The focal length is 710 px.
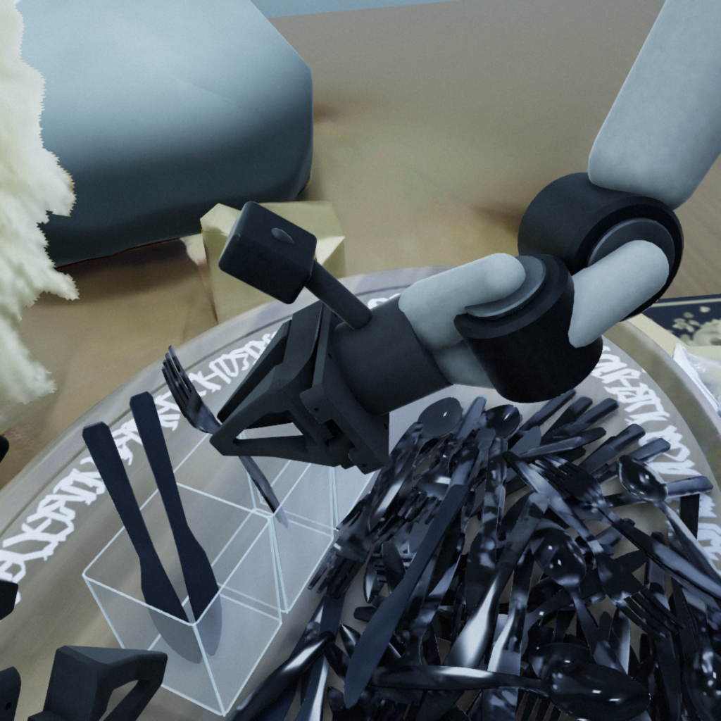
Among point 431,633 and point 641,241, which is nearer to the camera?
point 641,241

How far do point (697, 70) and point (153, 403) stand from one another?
0.322 meters

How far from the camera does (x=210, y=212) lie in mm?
1258

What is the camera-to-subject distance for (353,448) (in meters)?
0.377

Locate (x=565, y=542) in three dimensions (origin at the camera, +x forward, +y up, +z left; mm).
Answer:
(449, -115, -129)

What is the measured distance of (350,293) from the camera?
14.68 inches

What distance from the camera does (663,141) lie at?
321 millimetres

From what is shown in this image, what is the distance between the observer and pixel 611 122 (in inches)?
13.33

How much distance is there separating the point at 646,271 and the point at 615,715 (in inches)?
8.83

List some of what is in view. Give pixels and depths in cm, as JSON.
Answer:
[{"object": "black knife", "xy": [146, 426], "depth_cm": 41.2}, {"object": "black fork", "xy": [435, 485], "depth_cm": 52.0}, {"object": "black spoon", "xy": [634, 469], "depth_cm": 54.1}, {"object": "black utensil", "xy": [706, 485], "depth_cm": 53.5}]

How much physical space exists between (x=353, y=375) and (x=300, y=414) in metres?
0.036

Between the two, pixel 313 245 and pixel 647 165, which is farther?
pixel 313 245

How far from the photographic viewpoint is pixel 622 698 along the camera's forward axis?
371 millimetres

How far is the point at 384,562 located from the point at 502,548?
0.262 ft

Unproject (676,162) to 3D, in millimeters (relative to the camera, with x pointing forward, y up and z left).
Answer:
(323, 90, -143)

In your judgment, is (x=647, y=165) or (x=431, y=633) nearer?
(x=647, y=165)

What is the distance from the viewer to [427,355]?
36.7 centimetres

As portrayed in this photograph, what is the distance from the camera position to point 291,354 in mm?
390
